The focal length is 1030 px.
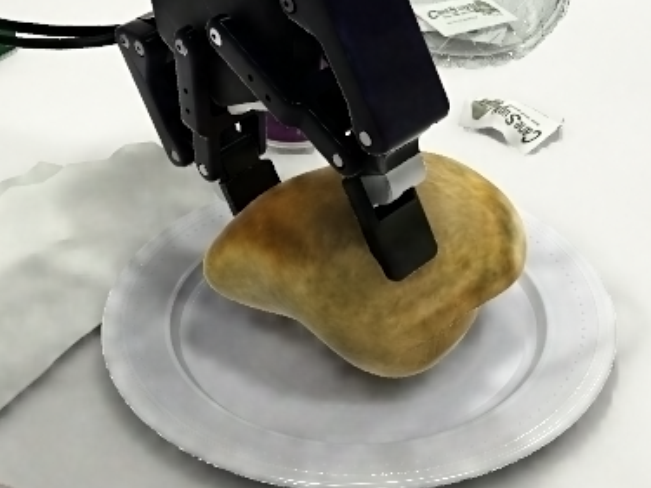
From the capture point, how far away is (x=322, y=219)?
333 millimetres

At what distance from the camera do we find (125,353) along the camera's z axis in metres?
0.365

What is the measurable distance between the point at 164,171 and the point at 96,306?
0.105m

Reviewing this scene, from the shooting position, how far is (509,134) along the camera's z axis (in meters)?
0.509

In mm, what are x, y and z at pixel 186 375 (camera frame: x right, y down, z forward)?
(-48, 46, 361)

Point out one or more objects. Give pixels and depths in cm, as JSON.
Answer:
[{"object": "bread rolls", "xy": [320, 256], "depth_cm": 32.8}, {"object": "cane sugar sachet", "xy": [502, 115], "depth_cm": 51.4}]

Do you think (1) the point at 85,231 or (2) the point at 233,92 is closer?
(2) the point at 233,92

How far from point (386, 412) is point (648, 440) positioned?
0.285 feet

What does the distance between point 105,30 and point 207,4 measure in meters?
0.084

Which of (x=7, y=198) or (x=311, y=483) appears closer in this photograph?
(x=311, y=483)

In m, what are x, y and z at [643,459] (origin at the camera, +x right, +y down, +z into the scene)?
(0.103, 0.069, 0.335)

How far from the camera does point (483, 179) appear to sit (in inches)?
14.53

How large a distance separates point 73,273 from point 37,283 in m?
0.015

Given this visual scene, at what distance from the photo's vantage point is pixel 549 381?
0.353m

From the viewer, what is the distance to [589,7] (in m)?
0.659

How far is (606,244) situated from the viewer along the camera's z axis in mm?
437

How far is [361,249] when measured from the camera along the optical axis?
1.078ft

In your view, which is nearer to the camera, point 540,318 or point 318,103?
point 318,103
